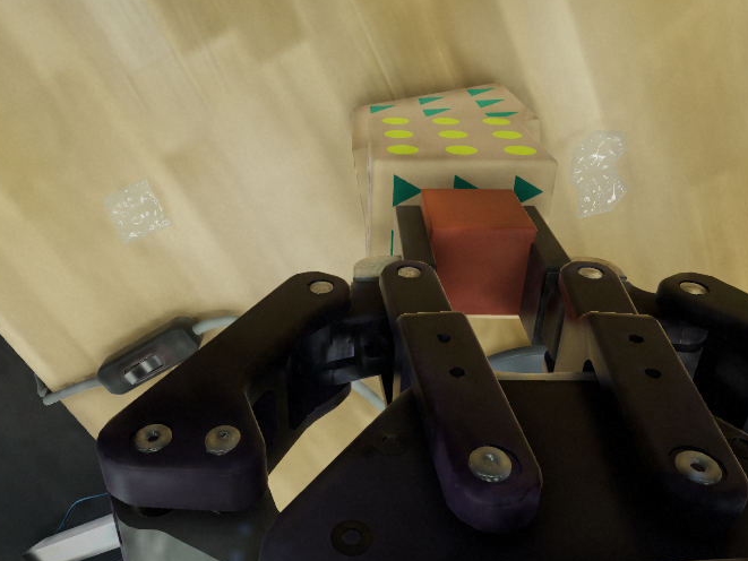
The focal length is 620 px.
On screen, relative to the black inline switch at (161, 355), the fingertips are higher.
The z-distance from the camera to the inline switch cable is 37 centimeters.
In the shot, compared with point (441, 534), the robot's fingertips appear higher.
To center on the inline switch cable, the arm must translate left.
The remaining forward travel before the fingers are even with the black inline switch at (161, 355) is 11 centimeters.
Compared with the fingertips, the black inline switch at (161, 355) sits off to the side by 13 centimeters left.
